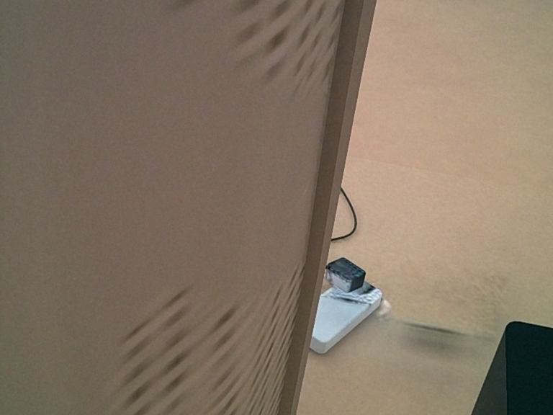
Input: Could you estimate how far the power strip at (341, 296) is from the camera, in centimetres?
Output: 150.3
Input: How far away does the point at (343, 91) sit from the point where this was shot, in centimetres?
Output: 55.3
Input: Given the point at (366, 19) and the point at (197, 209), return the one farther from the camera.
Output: point at (366, 19)
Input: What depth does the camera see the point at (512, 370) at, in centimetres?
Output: 114.2
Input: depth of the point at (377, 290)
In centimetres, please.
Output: 152.1
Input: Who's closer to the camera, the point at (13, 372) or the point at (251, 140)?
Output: point at (13, 372)
